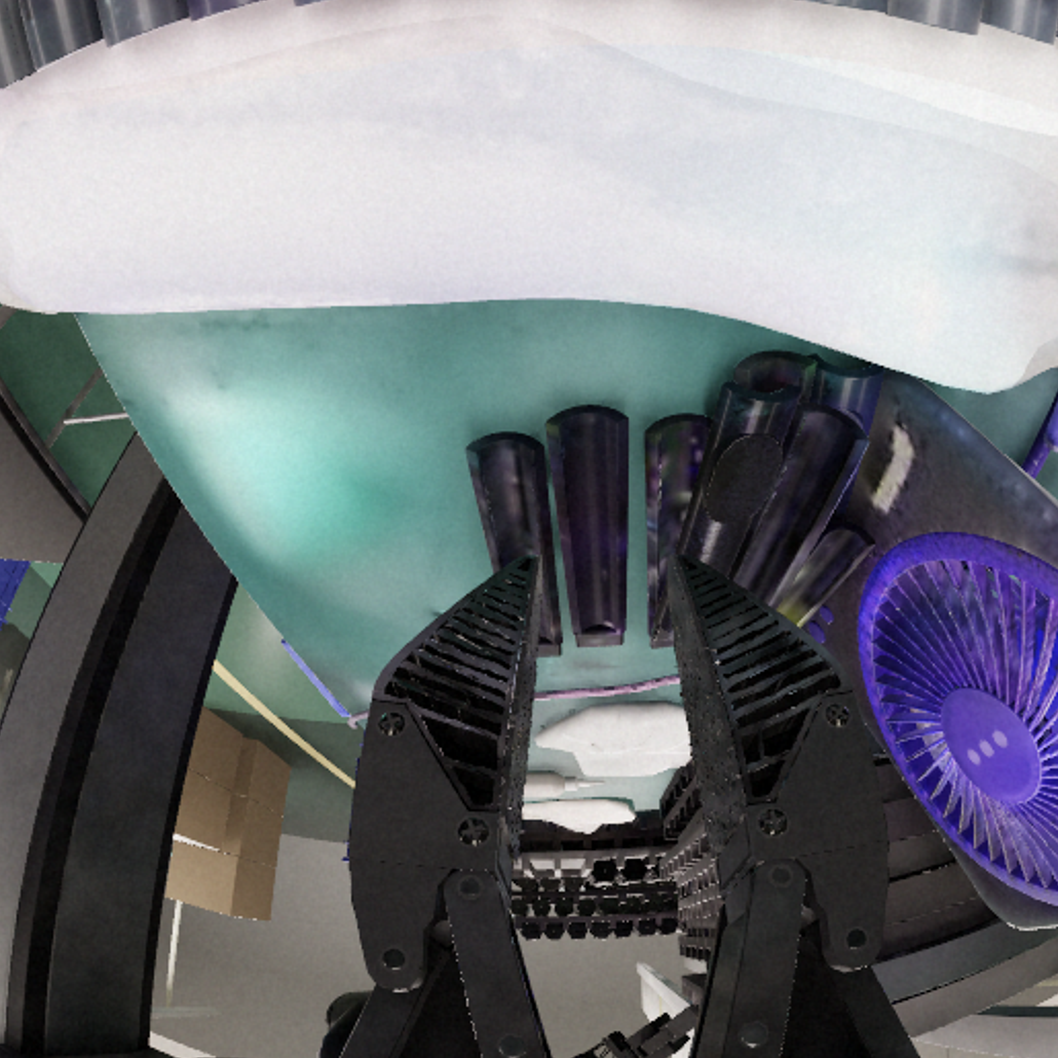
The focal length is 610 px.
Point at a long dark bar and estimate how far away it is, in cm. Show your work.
Location: (598, 543)
Opposite edges: (558, 525), (628, 525)
Size in the image = 628 - 558 = 70 px
True size ~ 2.2 cm
Depth = focal length * true size / size in the image = 610 * 2.2 / 70 = 19.2 cm
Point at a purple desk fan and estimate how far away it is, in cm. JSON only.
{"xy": [1011, 744], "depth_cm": 12.8}
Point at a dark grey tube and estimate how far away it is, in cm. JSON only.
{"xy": [62, 23], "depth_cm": 7.0}
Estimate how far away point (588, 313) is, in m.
0.145
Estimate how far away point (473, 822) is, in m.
0.080
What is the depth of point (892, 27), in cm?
9.0
